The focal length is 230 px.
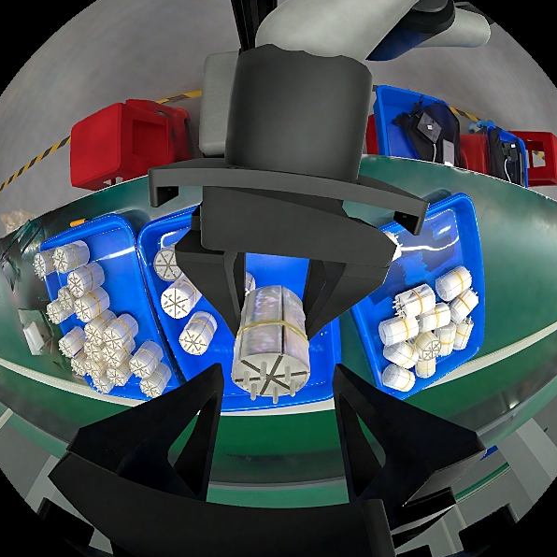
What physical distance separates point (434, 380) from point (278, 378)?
1.392 ft

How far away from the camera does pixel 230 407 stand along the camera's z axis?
0.361 metres

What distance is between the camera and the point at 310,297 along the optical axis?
0.138m

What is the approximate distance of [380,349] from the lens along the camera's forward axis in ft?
1.170

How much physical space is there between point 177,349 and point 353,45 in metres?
0.374

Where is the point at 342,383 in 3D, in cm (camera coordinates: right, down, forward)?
(2.7, 4.4, 8.9)

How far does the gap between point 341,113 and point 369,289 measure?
6.6 cm

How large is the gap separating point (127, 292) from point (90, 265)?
76mm

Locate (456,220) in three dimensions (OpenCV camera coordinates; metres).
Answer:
(0.287, -0.096, 0.290)

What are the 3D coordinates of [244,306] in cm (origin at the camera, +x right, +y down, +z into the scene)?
(-2.0, 1.6, 13.6)

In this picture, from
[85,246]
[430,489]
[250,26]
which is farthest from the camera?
[250,26]

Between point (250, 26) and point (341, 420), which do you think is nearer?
point (341, 420)

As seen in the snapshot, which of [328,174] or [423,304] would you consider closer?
[328,174]

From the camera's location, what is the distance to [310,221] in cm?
7.4

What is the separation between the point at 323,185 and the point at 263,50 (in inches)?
2.02

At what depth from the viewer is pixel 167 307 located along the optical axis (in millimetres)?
263

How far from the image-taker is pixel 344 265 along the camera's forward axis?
0.080m

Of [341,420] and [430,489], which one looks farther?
[341,420]

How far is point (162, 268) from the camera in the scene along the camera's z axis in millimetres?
247

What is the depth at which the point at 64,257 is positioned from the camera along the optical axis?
236 millimetres

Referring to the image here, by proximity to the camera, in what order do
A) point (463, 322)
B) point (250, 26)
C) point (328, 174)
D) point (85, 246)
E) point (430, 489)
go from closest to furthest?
point (430, 489), point (328, 174), point (85, 246), point (463, 322), point (250, 26)

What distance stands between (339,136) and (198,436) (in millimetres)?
125

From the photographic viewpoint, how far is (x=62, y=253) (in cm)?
23.5
